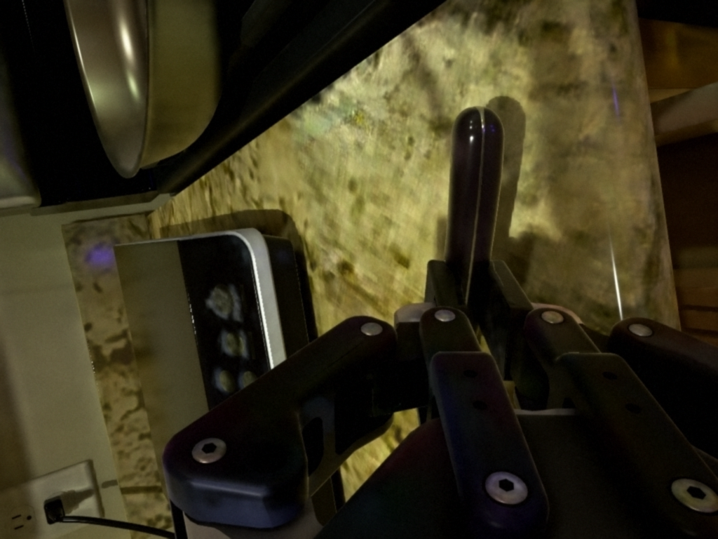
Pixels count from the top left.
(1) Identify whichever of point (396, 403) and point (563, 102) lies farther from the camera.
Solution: point (563, 102)
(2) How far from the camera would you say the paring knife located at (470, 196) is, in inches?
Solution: 5.7
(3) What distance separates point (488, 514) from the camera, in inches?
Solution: 2.6
